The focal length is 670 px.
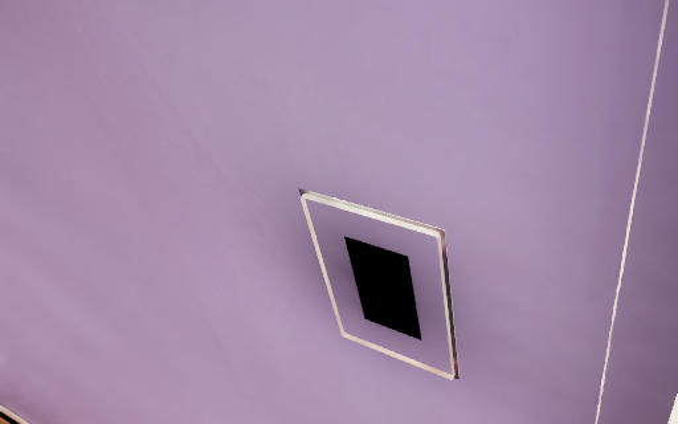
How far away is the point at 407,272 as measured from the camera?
1.109ft

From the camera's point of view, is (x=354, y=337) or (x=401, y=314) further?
(x=354, y=337)

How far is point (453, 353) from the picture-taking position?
0.368 meters

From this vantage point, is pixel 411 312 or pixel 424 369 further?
pixel 424 369

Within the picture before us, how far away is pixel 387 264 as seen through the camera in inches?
13.49

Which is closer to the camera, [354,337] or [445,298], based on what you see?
[445,298]

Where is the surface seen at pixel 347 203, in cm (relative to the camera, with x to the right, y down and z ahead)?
(0.4, -0.4, 32.5)

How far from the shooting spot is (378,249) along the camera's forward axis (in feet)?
1.109

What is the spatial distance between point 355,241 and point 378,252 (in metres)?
0.013

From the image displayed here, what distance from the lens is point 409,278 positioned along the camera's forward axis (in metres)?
0.341

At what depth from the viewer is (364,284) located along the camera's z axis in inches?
14.48

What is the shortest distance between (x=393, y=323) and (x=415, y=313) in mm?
24

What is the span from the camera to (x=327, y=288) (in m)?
0.387

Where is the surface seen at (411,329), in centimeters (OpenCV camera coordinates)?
(4.0, 6.5, 37.4)

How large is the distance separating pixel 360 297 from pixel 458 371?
69 mm

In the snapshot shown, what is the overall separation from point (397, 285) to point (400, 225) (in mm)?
52

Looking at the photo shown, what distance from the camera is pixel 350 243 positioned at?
0.347m
